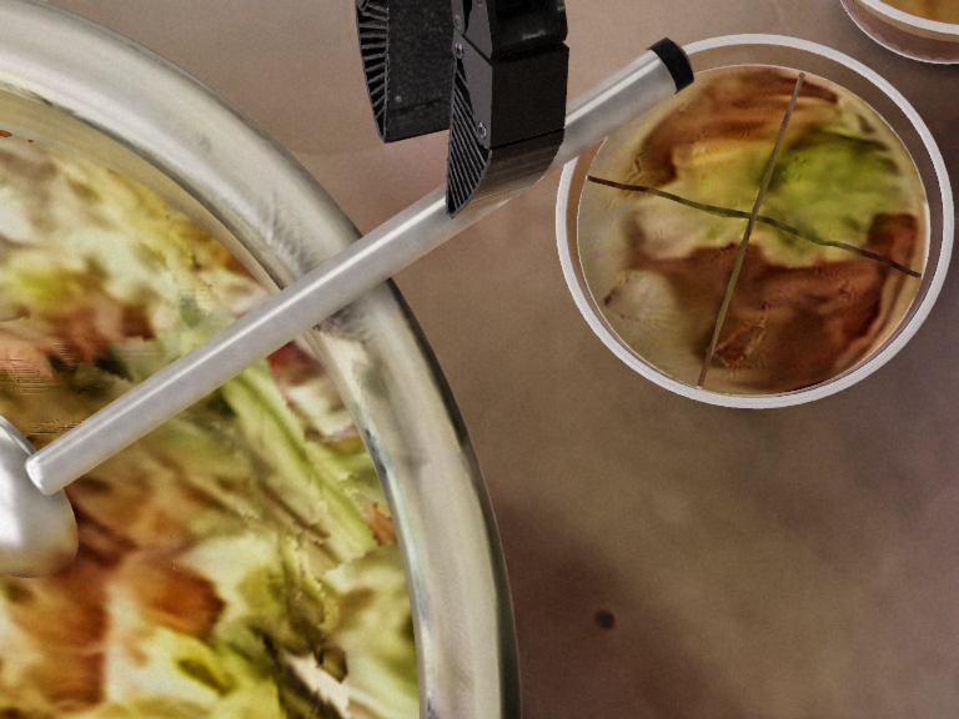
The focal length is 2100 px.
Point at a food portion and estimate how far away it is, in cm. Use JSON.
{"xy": [796, 288], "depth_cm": 77.6}
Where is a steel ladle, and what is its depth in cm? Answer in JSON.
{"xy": [45, 473], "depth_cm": 67.7}
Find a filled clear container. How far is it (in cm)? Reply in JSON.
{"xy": [879, 102], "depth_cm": 79.1}
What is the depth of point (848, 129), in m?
0.79
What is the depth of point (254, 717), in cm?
70.4
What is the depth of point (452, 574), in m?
0.68
